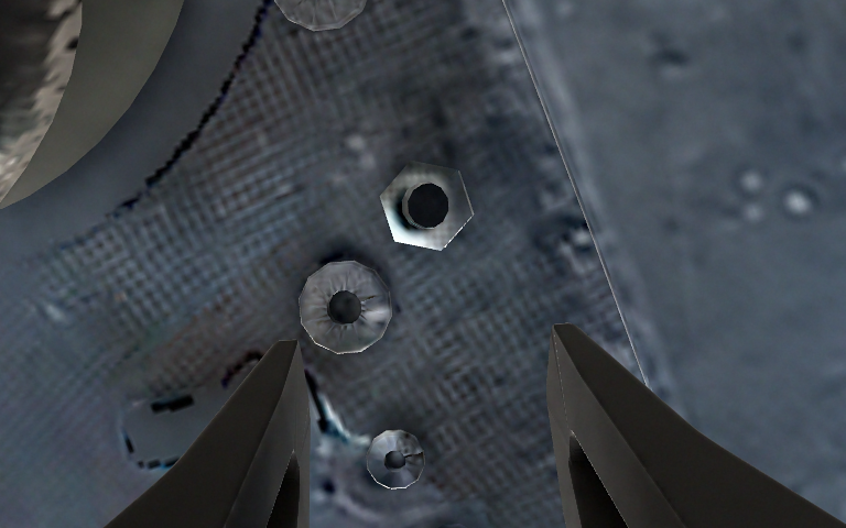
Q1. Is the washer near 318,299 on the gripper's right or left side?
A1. My answer: left.

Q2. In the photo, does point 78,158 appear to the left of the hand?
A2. yes

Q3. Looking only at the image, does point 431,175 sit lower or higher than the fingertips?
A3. Point 431,175 is higher in the image.

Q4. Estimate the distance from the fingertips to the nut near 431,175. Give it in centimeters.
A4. Around 5.1cm, I'd say.

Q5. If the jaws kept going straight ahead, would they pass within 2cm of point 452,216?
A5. yes

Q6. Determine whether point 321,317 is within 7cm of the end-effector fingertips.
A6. yes

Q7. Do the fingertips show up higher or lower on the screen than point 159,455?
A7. The fingertips are higher in the photo.

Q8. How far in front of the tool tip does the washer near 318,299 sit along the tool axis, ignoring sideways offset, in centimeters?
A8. 4.6cm from the fingertips.

